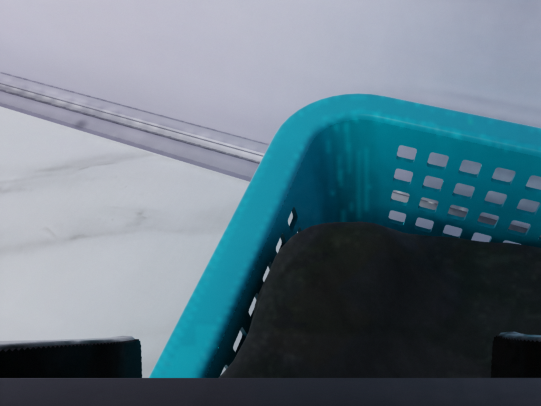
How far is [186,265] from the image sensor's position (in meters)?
0.277

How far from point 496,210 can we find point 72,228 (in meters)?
0.236

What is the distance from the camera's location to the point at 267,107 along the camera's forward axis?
12.83 inches

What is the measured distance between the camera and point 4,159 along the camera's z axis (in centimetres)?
33.5

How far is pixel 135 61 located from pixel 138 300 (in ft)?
0.571

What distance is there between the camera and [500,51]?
0.234 m

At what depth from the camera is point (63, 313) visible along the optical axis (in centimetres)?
26.2

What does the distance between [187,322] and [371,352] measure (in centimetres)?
5.5

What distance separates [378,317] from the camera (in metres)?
0.146

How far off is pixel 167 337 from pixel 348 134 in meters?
0.140

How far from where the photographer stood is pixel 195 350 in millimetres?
142

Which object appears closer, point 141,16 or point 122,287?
point 122,287

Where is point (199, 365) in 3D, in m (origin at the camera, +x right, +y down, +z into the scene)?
(-0.020, 0.047, 0.140)

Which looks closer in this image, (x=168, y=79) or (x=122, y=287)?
(x=122, y=287)

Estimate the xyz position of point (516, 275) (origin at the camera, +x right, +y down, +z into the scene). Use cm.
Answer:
(9.1, 2.7, 17.8)

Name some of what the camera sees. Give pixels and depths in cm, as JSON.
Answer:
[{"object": "teal plastic basket", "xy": [356, 171], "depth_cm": 21.8}]

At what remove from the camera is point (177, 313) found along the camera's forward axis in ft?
0.852

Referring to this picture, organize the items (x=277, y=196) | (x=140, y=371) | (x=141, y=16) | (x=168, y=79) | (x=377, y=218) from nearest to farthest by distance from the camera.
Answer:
(x=140, y=371) < (x=277, y=196) < (x=377, y=218) < (x=141, y=16) < (x=168, y=79)
